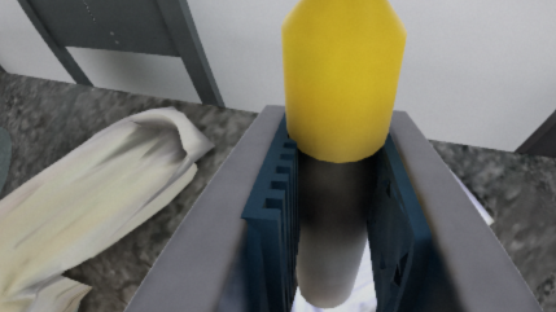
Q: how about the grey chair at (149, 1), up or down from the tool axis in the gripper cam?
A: up
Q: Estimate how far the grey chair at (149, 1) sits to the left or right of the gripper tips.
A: left: 24.8 cm
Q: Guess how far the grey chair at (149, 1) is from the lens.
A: 37.7 cm
